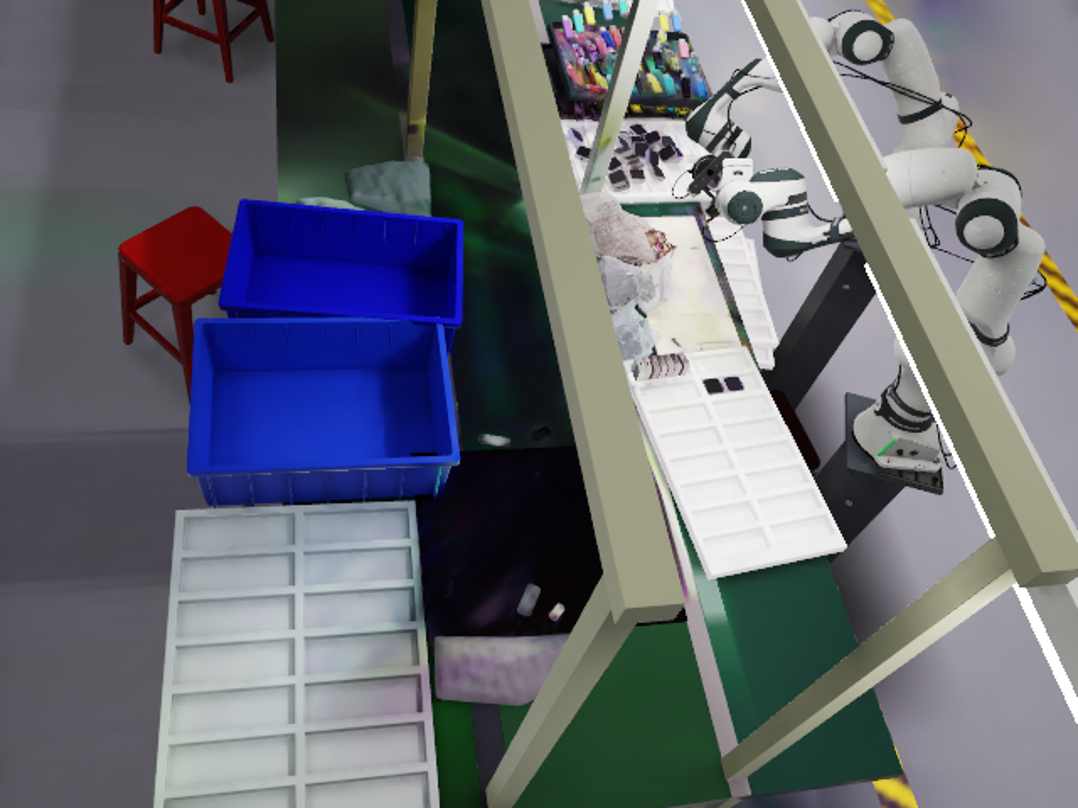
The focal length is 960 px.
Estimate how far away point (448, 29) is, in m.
2.98
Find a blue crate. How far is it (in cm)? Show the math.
Pixel: (280, 260)
Endpoints: (229, 248), (461, 289)
Apparent span = sqrt((461 - 229)^2 + (289 - 248)^2) = 236 px
True span ≈ 52.0 cm
Depth = focal length * true span / apparent span = 960 * 52.0 / 236 = 211.5 cm
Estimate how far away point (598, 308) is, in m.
1.08
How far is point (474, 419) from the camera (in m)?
2.16
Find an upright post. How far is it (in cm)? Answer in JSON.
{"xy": [620, 90], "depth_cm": 226.8}
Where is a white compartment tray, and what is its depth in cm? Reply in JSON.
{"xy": [768, 489], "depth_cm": 218.6}
